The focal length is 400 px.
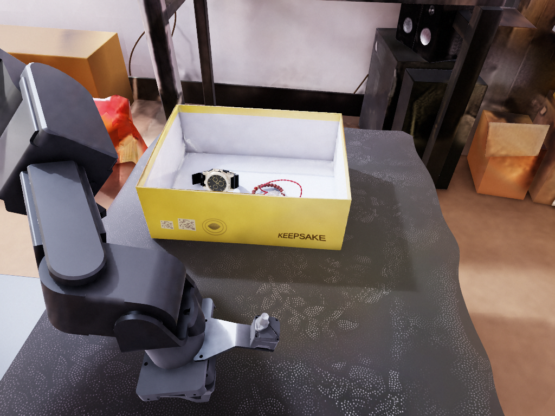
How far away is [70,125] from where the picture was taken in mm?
409

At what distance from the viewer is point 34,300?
78.6cm

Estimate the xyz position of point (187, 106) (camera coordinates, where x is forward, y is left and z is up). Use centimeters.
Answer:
(75.6, 17.1, 19.2)

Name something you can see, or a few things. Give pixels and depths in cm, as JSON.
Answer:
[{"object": "small carton", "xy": [510, 173], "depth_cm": 139.1}, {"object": "speaker", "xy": [412, 19], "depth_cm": 130.9}]

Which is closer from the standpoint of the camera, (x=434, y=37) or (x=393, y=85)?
(x=434, y=37)

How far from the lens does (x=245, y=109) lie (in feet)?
2.474

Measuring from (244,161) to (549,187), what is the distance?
1.168 meters

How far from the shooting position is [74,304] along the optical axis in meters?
0.313

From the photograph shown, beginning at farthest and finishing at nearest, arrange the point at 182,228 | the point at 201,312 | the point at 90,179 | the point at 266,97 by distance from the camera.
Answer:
1. the point at 266,97
2. the point at 182,228
3. the point at 90,179
4. the point at 201,312

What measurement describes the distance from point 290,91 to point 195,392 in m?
1.610

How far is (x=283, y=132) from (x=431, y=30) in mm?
756

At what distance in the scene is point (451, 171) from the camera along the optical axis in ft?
4.661

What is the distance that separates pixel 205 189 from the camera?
743mm

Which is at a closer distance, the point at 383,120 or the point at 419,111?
the point at 419,111

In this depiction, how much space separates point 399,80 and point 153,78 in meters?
1.127

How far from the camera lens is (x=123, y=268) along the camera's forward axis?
1.099ft

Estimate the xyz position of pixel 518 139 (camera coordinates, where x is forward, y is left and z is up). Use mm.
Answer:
(1290, -779, 222)

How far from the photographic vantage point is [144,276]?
334 millimetres
